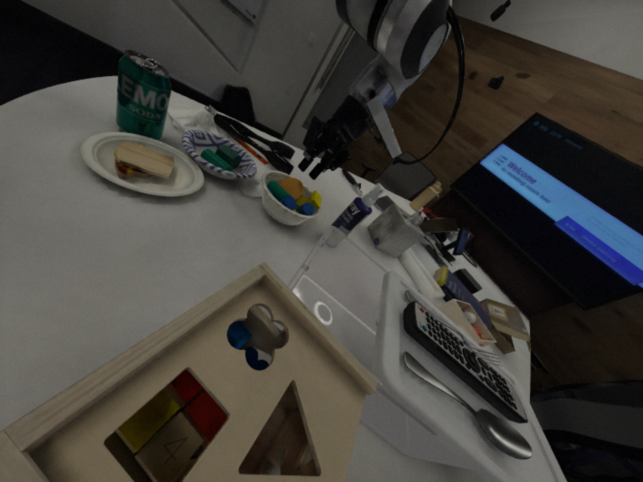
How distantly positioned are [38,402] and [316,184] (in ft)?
2.309

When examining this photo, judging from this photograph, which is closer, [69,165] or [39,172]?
[39,172]

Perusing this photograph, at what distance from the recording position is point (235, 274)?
0.312 meters

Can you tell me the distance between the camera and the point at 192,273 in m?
0.274

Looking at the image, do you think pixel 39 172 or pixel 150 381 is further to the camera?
pixel 39 172

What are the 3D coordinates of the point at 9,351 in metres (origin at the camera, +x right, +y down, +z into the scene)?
(-0.241, 0.086, 0.155)

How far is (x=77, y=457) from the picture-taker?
2.98 inches

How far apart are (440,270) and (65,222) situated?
1045 millimetres

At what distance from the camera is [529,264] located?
5.033ft

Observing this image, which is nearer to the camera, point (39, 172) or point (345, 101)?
point (39, 172)

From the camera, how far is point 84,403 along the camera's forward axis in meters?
0.078

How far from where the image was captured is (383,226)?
0.689m

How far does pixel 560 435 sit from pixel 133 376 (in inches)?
48.60

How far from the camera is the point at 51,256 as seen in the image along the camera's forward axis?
0.202 meters

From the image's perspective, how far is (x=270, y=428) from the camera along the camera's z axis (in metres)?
0.208

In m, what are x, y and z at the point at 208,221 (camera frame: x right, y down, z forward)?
(-0.195, -0.034, 0.344)

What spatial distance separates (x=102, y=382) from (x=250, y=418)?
0.072 metres

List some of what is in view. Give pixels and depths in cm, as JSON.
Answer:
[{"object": "green soda can", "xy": [135, 102], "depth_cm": 32.2}, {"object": "silver spoon", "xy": [510, 448], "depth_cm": 22.6}, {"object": "block", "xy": [177, 454], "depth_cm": 14.5}, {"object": "remote", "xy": [502, 395], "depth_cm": 26.1}]
